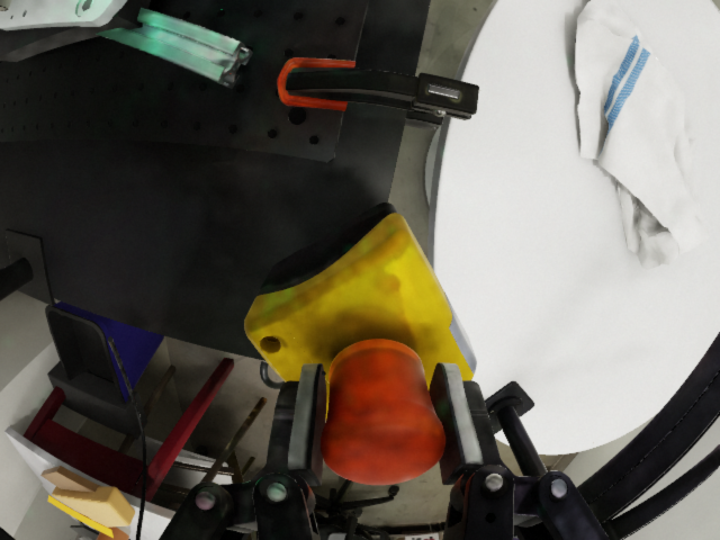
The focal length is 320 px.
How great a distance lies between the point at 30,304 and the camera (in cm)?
90.3

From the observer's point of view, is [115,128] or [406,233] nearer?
[406,233]

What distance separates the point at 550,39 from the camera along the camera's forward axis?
0.702 ft

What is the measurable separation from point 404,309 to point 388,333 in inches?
0.42

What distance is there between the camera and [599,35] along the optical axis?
0.588ft

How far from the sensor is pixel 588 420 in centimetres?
41.5

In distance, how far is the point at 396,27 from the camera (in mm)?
155

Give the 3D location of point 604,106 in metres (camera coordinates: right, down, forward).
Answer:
(0.251, -0.168, 0.226)

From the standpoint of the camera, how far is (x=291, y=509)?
0.190ft

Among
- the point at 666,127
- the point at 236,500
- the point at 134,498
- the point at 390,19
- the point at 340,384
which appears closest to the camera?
the point at 236,500

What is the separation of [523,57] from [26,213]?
1.667ft

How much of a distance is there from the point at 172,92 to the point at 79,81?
0.099 metres

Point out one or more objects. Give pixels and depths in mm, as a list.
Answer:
- emergency stop box (379, 329): 111 mm
- white towel (620, 109): 208 mm

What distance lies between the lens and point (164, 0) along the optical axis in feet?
0.417

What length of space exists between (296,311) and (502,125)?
253 mm

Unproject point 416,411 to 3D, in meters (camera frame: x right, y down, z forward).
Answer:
(0.015, 0.037, 0.077)

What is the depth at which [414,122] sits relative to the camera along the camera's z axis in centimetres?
22.3

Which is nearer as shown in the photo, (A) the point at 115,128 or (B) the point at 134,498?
(A) the point at 115,128
